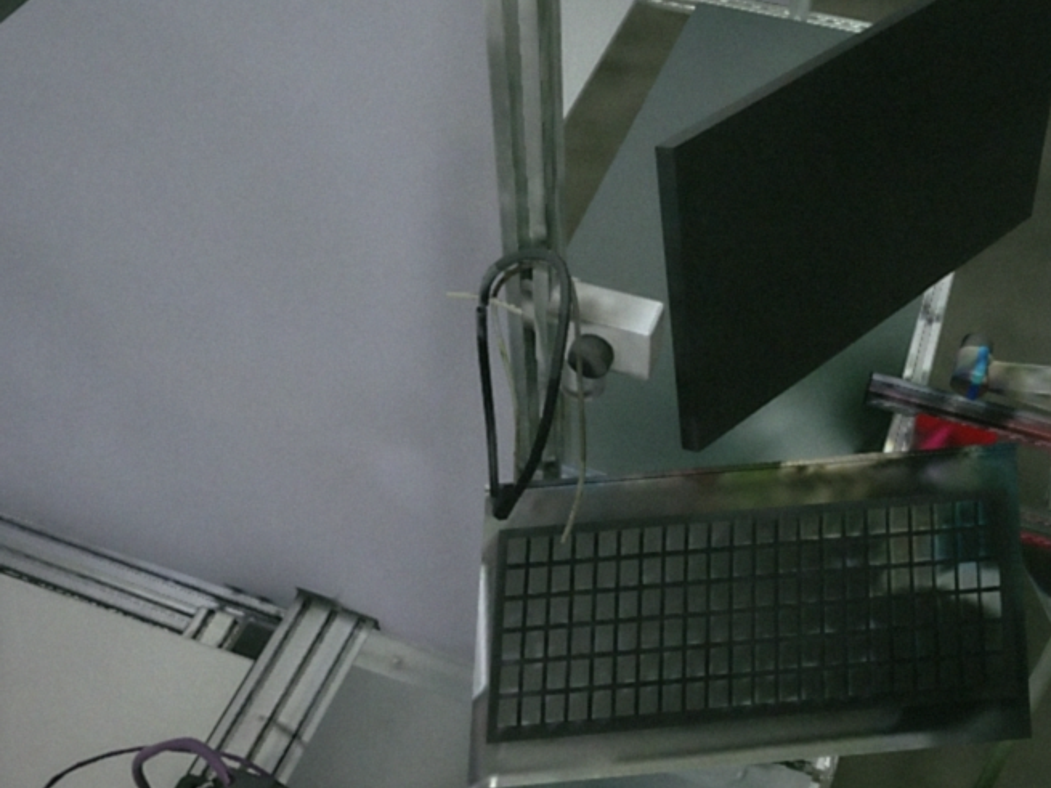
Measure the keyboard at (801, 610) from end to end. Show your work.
Physical span ≈ 34.8 cm
Edge pixels: (492, 636), (1012, 594)
Span in pixels = √((1012 − 492)² + (636 − 594)²) = 522 px
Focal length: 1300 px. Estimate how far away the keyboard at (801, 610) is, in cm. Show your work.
Depth = focal length × physical span / span in pixels = 1300 × 34.8 / 522 = 86.7 cm
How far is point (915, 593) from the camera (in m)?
0.874
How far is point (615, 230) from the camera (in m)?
1.700
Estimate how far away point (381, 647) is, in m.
1.268
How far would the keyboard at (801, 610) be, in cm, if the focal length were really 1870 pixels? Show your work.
Depth = focal length × physical span / span in pixels = 1870 × 34.8 / 522 = 124.7 cm
